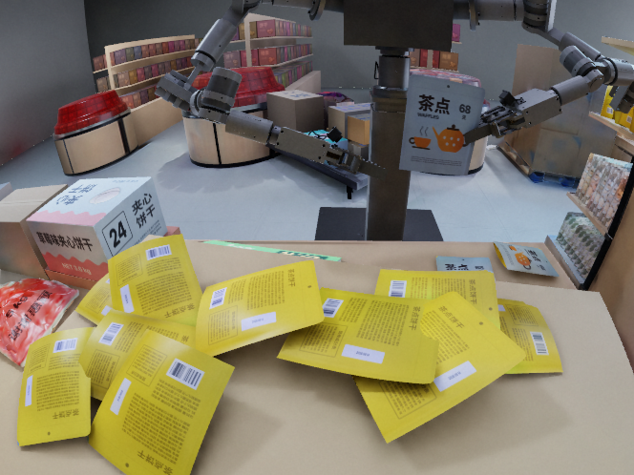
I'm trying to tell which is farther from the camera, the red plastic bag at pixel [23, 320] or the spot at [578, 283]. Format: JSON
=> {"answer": "spot at [578, 283]"}
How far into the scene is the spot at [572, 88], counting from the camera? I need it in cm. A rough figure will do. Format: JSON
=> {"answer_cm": 48}
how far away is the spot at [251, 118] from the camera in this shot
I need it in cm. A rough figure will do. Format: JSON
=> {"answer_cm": 58}
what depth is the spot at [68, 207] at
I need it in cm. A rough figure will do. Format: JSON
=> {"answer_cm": 74}
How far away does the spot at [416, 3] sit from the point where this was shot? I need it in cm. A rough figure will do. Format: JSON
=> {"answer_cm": 74}
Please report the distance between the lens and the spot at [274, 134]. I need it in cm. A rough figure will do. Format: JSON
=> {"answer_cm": 59}
